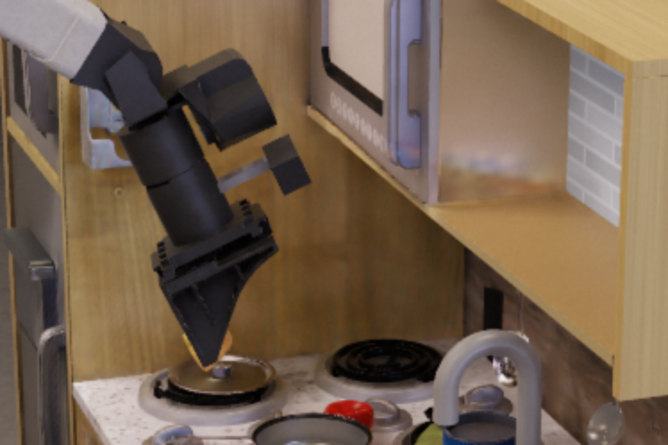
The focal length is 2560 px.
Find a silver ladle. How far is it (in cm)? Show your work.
Location: (601, 435)
Endpoints: (587, 444), (621, 411)
Size in pixels = sqrt((621 - 587)^2 + (444 - 411)^2) = 47 px
Actual size ≈ 3.8 cm
Distance from the camera = focal length * actual size / size in pixels = 2560 * 3.8 / 47 = 207.0 cm
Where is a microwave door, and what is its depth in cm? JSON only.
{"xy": [358, 38], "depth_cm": 220.2}
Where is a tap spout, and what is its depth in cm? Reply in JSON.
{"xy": [450, 376], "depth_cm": 190.9}
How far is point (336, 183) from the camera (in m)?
2.37
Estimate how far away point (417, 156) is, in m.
2.06
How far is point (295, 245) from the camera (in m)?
2.37
